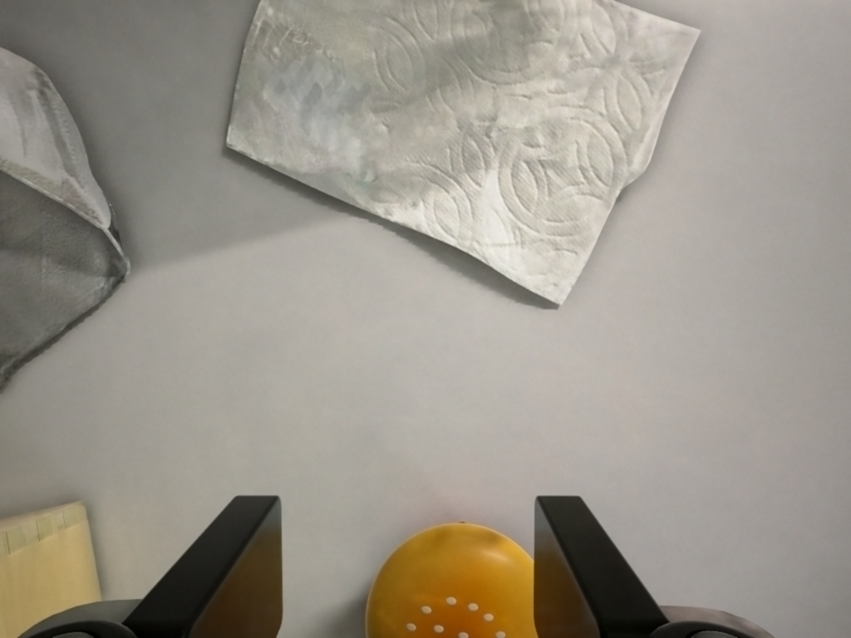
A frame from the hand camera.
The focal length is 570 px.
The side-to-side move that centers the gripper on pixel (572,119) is 7cm to the right.
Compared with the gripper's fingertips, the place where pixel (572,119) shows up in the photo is higher.
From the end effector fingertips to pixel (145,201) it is 24cm.
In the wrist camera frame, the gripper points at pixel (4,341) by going up.
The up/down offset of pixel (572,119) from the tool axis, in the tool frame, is 12cm up.
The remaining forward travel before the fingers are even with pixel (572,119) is 17cm.
